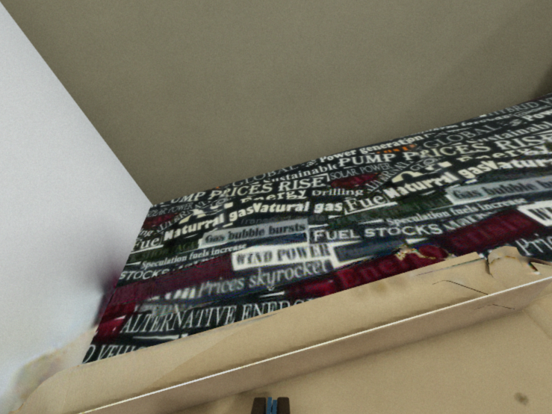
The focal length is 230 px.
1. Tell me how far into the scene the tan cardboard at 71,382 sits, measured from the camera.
Approx. 0.162 m.
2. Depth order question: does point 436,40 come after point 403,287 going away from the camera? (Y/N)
Y.
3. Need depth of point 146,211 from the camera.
Approx. 0.450 m.
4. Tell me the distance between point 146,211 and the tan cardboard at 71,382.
Approx. 0.324 m.
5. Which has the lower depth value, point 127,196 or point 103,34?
Point 103,34.
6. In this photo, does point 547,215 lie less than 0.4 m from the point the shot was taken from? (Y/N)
Y.
